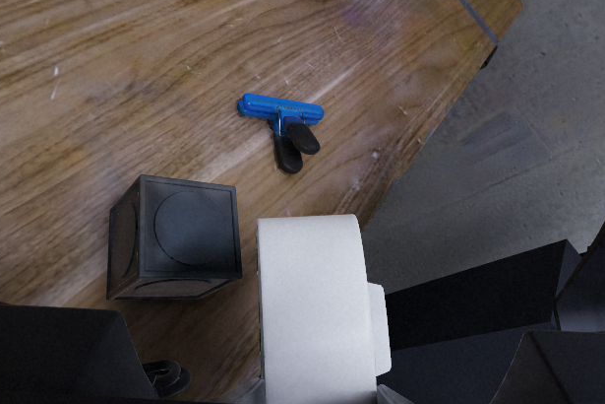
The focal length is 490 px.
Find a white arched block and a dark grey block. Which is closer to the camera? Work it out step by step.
White arched block: pixel (323, 356), depth: about 13.5 cm
Dark grey block: pixel (175, 239), depth: about 24.5 cm
Compare the depths: 13.5 < 24.5
Answer: white arched block
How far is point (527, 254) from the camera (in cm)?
63.7
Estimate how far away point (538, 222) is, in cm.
108.4
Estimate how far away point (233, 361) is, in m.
0.29
